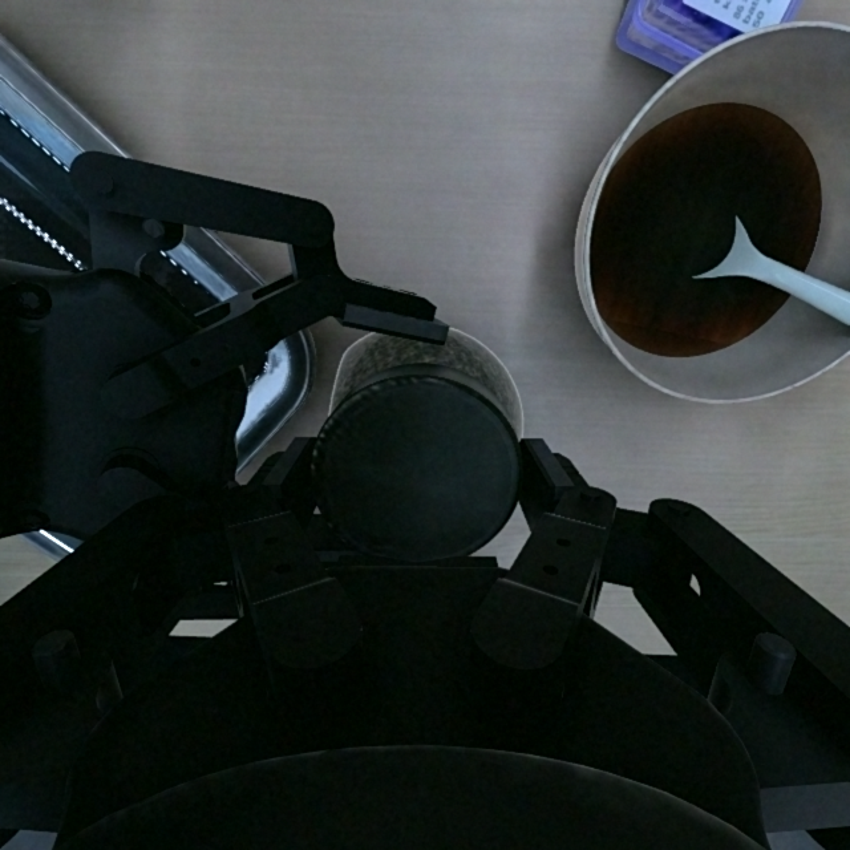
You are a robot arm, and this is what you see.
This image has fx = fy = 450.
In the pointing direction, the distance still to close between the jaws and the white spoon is 4 cm.
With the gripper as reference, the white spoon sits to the right.
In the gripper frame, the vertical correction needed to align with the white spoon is 6 cm up.
